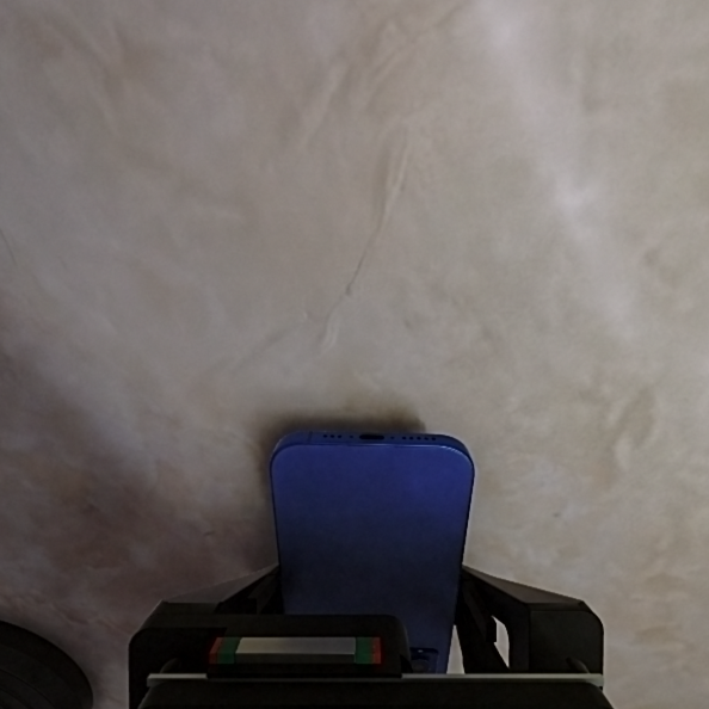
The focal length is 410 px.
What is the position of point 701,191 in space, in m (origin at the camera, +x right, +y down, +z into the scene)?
(0.113, -0.053, 0.132)

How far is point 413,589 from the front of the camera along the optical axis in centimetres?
16.4

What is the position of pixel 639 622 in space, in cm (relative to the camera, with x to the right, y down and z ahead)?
(14.5, 13.5, 20.8)

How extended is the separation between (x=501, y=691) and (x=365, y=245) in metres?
0.125

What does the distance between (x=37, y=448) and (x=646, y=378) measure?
0.823ft

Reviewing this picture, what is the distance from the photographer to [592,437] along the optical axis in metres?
0.168

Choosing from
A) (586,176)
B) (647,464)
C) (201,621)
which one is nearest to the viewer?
(201,621)

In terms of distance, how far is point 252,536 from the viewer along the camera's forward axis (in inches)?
7.62

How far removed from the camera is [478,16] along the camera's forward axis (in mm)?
116

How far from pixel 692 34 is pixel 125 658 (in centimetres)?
36.0

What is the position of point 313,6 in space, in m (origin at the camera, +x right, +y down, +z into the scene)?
(-0.012, -0.100, 0.117)

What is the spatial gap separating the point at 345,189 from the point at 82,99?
8.5 centimetres

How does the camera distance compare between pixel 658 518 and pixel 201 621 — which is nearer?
pixel 201 621

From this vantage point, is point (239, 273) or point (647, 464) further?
point (647, 464)

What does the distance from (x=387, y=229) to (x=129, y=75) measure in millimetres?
91

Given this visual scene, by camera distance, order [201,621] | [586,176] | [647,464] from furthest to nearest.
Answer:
[647,464] → [586,176] → [201,621]

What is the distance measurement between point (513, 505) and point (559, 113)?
0.153 m

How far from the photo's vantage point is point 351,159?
0.132 m

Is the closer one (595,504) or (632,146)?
(632,146)

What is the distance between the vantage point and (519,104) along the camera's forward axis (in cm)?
12.4

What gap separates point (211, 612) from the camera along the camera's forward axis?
112 mm

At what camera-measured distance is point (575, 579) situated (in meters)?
0.198

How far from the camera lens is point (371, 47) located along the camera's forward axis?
12.0 cm
